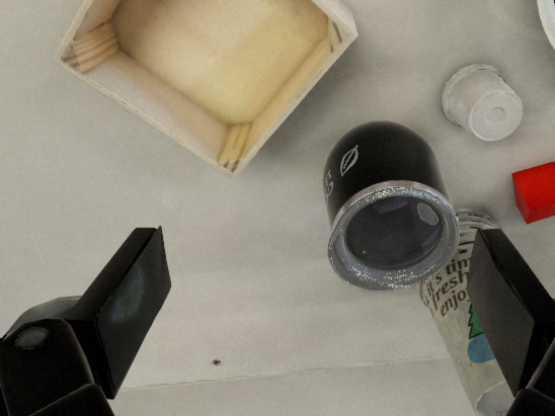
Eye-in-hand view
How far is the black tumbler at (388, 223) located from the wooden box at (210, 11) (centimeters)?
19.1
In this image, is the black tumbler at (388, 223) narrower than 4 centimetres? (yes/no)
No.
